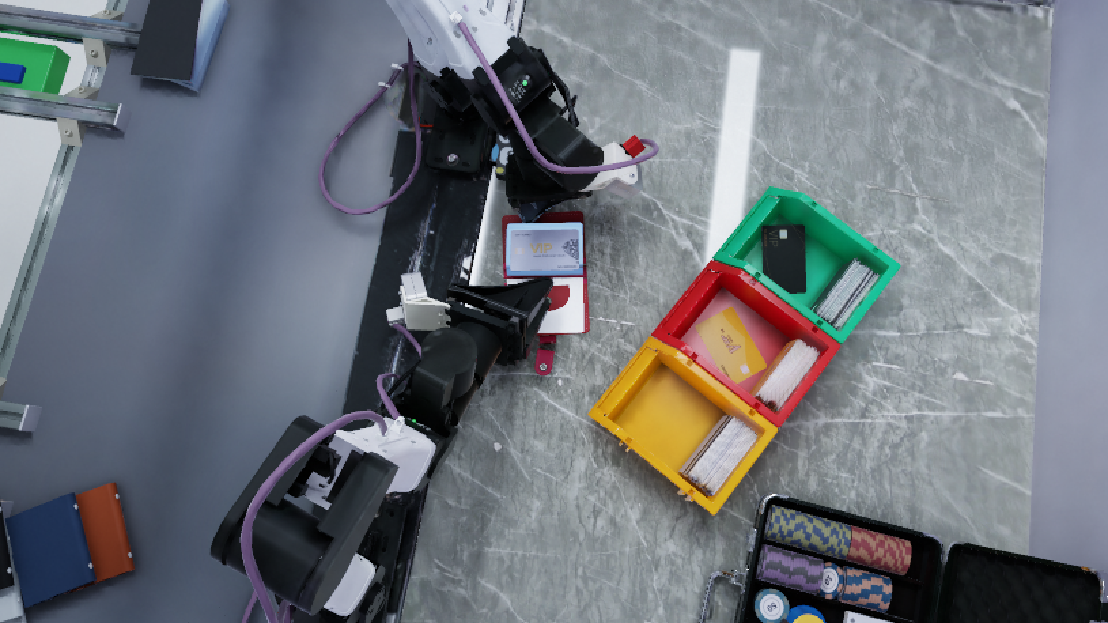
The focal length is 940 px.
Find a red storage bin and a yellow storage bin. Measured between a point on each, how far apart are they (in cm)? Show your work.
Red storage bin: at (771, 312), depth ≈ 111.9 cm
Yellow storage bin: at (674, 393), depth ≈ 114.0 cm
Offset across the image ≈ 15.1 cm
Depth offset = 114.0 - 111.9 = 2.1 cm
Total distance = √(offset across the image² + depth offset²) = √(15.1² + 2.1²) = 15.2 cm
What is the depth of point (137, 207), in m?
1.21
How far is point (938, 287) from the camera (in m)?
1.17
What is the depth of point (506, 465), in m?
1.12
